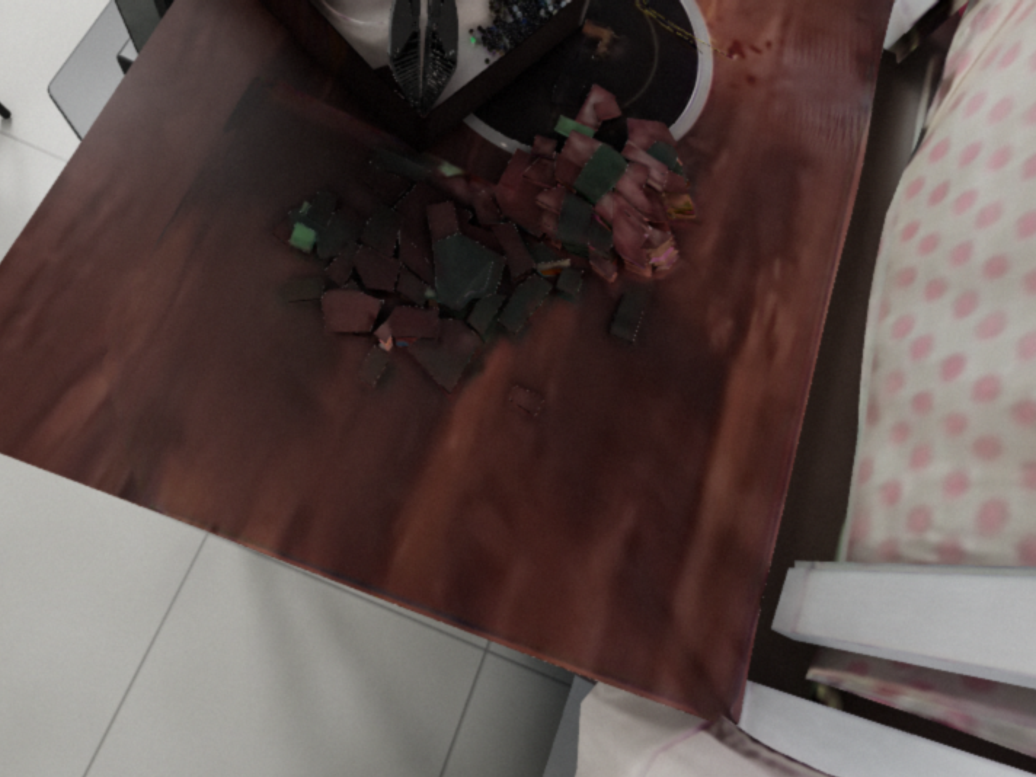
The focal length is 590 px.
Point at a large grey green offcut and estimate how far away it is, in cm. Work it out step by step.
Location: (466, 264)
Edges: (435, 261), (495, 291)
Size in the image = sqrt((495 - 435)^2 + (291 - 261)^2) = 67 px
Actual size ≈ 6.0 cm
Depth = focal length * actual size / size in the image = 590 * 6.0 / 67 = 52.8 cm
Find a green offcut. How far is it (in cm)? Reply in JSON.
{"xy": [608, 162], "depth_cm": 55.9}
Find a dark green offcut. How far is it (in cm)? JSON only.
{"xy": [572, 221], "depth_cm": 54.7}
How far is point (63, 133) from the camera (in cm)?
131.2
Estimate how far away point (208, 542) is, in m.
1.162
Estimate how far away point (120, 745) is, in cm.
106.5
